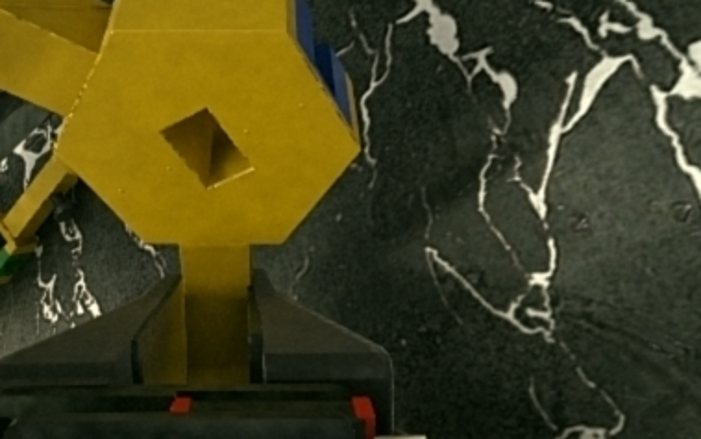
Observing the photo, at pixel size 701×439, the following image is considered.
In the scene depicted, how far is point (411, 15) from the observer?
9.02 inches

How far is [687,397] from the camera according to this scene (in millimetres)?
176

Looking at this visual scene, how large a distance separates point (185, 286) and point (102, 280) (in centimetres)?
12.9

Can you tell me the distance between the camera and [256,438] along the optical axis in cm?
10.7

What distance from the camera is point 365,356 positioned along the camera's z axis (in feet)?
0.425

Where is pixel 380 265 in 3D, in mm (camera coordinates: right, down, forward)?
(8, 13, 223)

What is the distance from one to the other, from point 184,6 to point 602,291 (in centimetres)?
11.8

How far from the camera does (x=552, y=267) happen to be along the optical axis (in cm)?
19.6

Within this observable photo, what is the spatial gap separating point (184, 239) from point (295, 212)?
25 mm

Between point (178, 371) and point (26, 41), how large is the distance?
8.4 centimetres

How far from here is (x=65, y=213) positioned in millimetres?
297

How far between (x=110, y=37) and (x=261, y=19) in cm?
2.6

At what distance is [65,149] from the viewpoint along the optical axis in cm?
14.3

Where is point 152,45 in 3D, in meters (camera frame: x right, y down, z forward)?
(-0.035, -0.030, 0.129)

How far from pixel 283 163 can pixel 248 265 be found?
3.3 cm

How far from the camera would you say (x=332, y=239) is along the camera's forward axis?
0.233 m

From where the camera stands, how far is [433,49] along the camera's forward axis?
0.733ft

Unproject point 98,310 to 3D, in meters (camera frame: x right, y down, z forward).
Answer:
(-0.099, 0.035, 0.289)
